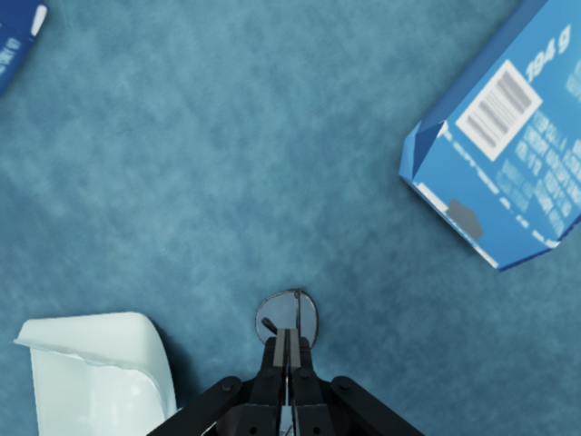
For the log: distance between the point at 370,375 and the point at 480,282? Measure in cm.
Answer:
11.7 centimeters.
So how far away from us is the point at 395,6 in this picture? Measure in cm.
Answer:
15.5 centimeters.
So how far away from us is the point at 158,48 in this picture? Measure in cm.
Answer:
15.7 centimeters.
